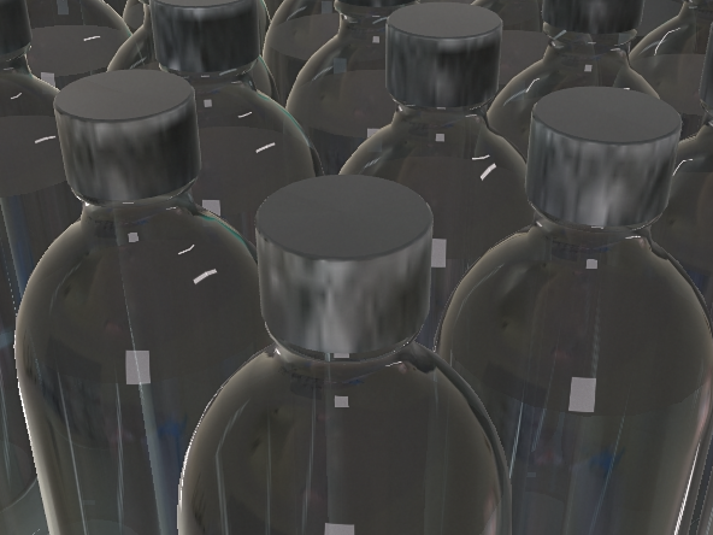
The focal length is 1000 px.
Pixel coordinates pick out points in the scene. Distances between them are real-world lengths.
[request] Length of the straight line joining the point at (352, 234) and the point at (548, 209)?
[reply] 56mm
[request] camera to the point at (612, 151) distance pls
[reply] 179mm
[request] Estimate the camera's range to the point at (278, 197).
[reply] 160mm
[request] what depth is the point at (571, 15) at
[reply] 274mm
[request] What's the depth of the point at (595, 103) in this frame?
[reply] 194mm
[request] Tell me how far into the scene the point at (548, 209) sits, measured from the camera.
[reply] 191mm
